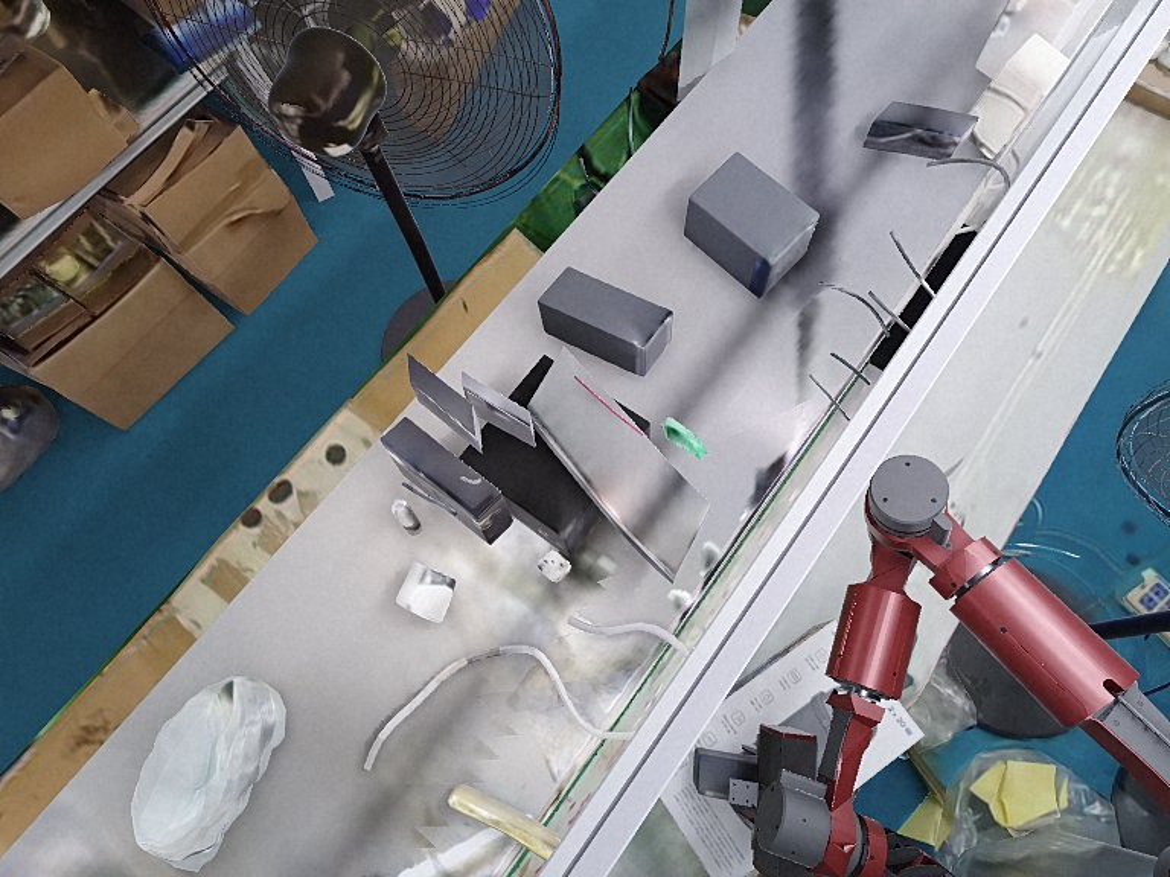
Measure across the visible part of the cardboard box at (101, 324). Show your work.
Physical size: about 44.8 cm
Edge pixels: (42, 384), (165, 261)
Apparent size = sqrt((165 - 42)^2 + (384 - 261)^2) = 174 px
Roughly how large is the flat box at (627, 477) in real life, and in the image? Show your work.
Physical size: about 22.2 cm
Edge pixels: (540, 384), (692, 546)
Apparent size = sqrt((692 - 540)^2 + (546 - 384)^2) = 222 px
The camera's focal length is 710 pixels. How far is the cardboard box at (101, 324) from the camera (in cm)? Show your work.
Distance from the camera = focal length * physical size / apparent size = 710 * 44.8 / 174 = 182.8 cm
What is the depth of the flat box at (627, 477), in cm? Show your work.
Distance from the camera = focal length * physical size / apparent size = 710 * 22.2 / 222 = 71.0 cm
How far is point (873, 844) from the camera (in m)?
0.64
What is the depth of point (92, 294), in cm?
185.4
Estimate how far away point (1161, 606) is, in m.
1.80
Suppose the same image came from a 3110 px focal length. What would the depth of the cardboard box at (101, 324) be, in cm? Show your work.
Distance from the camera = focal length * physical size / apparent size = 3110 * 44.8 / 174 = 800.7 cm
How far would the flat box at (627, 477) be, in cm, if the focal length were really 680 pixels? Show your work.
Distance from the camera = focal length * physical size / apparent size = 680 * 22.2 / 222 = 68.0 cm
